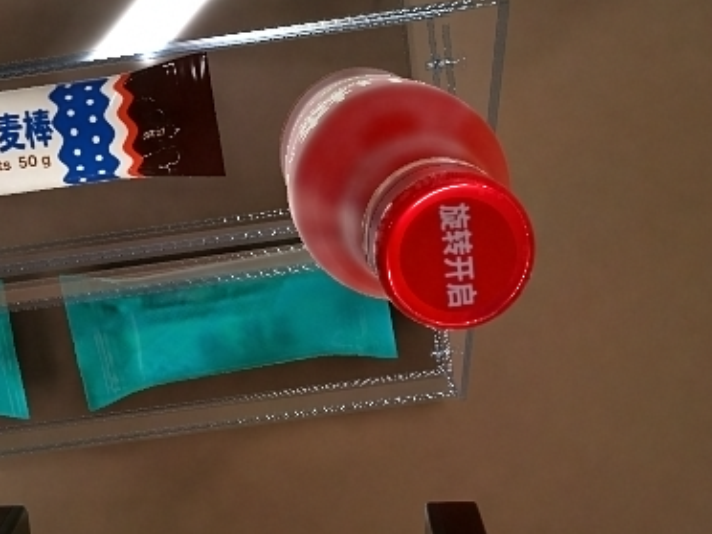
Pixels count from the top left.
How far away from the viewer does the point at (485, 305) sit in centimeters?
~20.1 cm
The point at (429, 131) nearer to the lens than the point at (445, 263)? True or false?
false
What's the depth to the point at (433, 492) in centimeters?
~48.9 cm
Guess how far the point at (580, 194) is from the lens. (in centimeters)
~46.9 cm
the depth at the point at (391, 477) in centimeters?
~48.6 cm
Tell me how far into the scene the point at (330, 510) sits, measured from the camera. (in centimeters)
~48.7 cm
